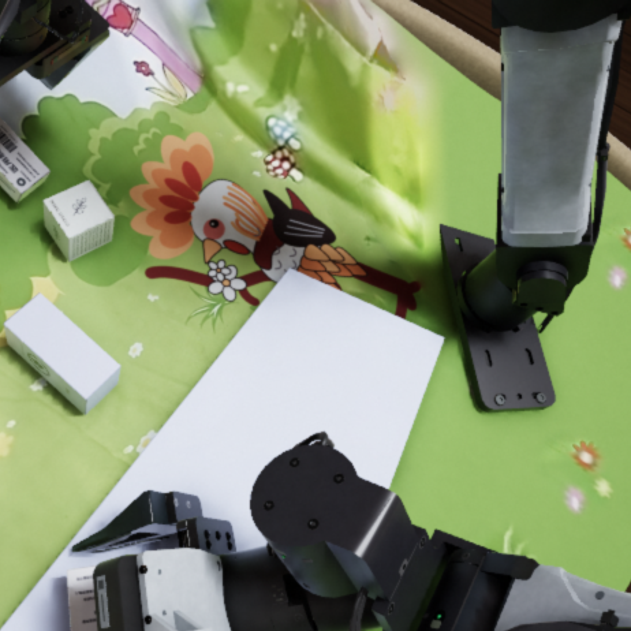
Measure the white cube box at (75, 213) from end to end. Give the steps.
True span ~ 5.3 cm
Edge pixels: (64, 190), (93, 249)
Span in the image = sqrt((93 - 64)**2 + (249 - 190)**2) = 66 px
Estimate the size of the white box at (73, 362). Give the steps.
True span ~ 8.9 cm
Edge pixels: (17, 311), (107, 394)
Span in the image = sqrt((107 - 17)**2 + (394 - 311)**2) = 122 px
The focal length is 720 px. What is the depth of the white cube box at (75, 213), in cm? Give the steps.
Depth = focal length * true span / span in the image = 720 * 5.3 / 66 = 57.8 cm
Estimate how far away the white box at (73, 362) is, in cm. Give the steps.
Depth = focal length * true span / span in the image = 720 * 8.9 / 122 = 52.5 cm
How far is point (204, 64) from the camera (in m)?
0.638
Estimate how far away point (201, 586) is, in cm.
38.8
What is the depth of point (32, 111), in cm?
60.9
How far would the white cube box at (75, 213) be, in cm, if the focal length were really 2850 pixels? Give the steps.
Depth = focal length * true span / span in the image = 2850 * 5.3 / 66 = 228.9 cm
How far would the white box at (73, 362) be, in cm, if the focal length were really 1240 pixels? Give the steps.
Depth = focal length * true span / span in the image = 1240 * 8.9 / 122 = 90.5 cm
